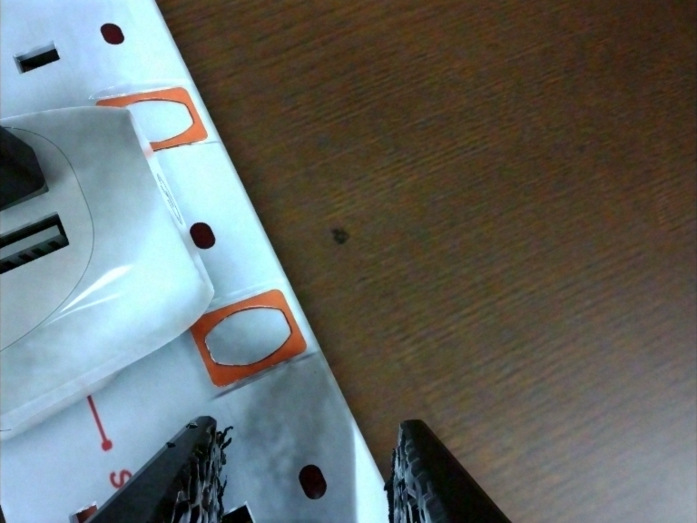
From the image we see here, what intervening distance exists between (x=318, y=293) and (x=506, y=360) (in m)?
0.048

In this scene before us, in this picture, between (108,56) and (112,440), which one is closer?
(112,440)

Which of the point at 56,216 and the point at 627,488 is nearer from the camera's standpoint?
the point at 56,216

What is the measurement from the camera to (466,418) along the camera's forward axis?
0.136 m

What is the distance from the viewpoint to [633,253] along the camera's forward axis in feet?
0.485

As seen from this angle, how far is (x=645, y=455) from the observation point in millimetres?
135

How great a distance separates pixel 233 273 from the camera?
12.0cm

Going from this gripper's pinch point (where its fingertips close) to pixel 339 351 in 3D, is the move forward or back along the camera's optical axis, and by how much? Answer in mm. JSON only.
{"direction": "forward", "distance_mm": 42}

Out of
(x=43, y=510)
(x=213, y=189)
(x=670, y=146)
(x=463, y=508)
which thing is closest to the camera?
(x=463, y=508)

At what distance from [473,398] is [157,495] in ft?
0.284

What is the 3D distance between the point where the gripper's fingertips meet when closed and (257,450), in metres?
0.016

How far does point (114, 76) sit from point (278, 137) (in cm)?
4.2

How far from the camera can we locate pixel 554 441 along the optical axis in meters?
0.135

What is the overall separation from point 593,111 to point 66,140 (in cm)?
13.2

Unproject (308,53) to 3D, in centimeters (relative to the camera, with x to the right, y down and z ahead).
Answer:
(-1.1, -5.8, 16.0)

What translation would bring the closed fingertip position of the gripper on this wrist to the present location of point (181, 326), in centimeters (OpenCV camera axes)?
(-2.2, -2.1, 0.1)

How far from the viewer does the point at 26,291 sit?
0.082 m

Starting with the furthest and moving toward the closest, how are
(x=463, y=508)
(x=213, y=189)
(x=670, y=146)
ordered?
(x=670, y=146) > (x=213, y=189) > (x=463, y=508)

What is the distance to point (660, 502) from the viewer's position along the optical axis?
132 millimetres

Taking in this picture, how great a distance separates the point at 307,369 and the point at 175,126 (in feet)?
0.205

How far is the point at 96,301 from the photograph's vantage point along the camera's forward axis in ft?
0.274

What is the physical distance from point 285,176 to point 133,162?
2.43 inches

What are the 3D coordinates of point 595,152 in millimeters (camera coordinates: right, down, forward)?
(66, -29, 155)

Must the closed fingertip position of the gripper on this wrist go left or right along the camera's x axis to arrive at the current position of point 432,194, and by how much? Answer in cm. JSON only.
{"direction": "right", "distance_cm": 2.8}

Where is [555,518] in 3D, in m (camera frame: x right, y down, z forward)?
(0.047, 0.058, 0.131)

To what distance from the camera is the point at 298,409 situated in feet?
0.372

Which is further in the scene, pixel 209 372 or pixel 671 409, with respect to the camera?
pixel 671 409
